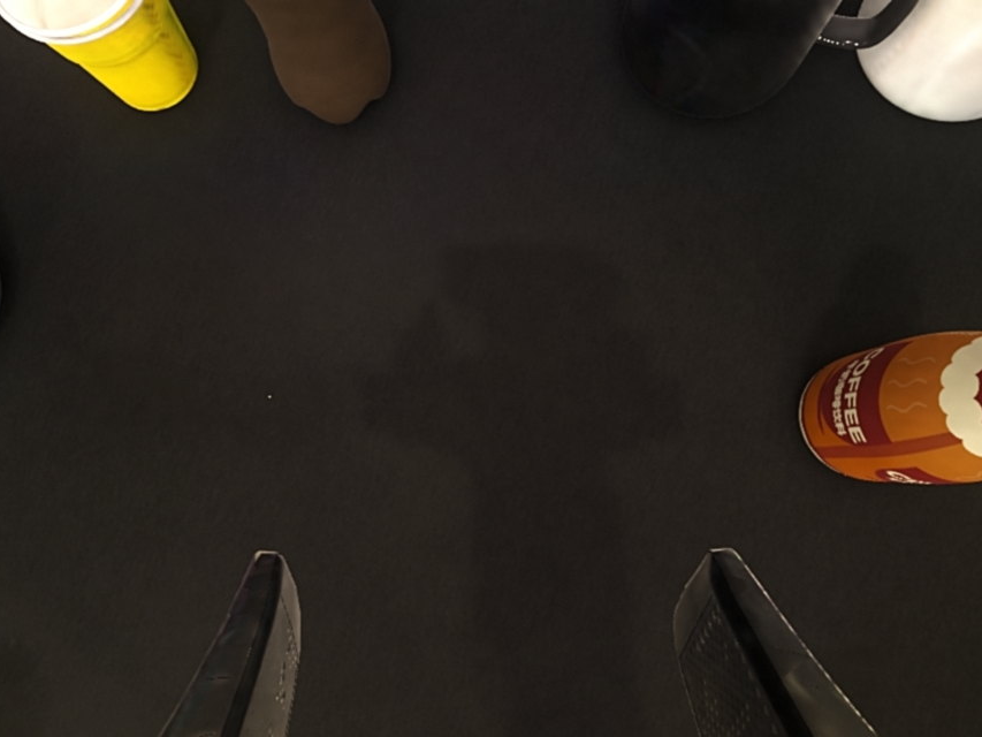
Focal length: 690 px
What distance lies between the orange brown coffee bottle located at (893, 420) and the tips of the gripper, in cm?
21.9cm
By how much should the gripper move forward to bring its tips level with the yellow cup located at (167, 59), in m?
0.305m
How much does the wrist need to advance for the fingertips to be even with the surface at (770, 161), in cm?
27.6cm
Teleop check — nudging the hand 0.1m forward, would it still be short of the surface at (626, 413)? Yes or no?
yes
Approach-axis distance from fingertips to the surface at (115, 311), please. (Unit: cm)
23.6cm
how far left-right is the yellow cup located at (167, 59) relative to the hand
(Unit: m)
left 0.146m
